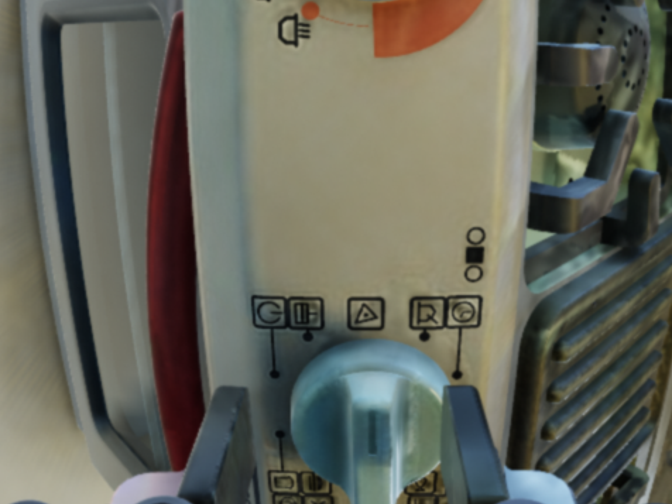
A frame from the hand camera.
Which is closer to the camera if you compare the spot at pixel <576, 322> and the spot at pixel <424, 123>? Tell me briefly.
Looks like the spot at pixel <424, 123>.
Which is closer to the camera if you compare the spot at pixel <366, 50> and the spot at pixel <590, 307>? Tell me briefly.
Looks like the spot at pixel <366, 50>.
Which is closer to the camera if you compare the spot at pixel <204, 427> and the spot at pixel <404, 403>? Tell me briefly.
Looks like the spot at pixel <204, 427>.
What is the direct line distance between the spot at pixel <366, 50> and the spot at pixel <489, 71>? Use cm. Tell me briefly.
About 2.7 cm.
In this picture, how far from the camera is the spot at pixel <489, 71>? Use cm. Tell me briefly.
Approximately 13.6 cm.
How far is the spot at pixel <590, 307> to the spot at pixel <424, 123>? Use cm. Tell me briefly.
Looks like 8.8 cm.
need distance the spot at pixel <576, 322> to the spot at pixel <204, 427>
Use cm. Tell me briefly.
~11.5 cm
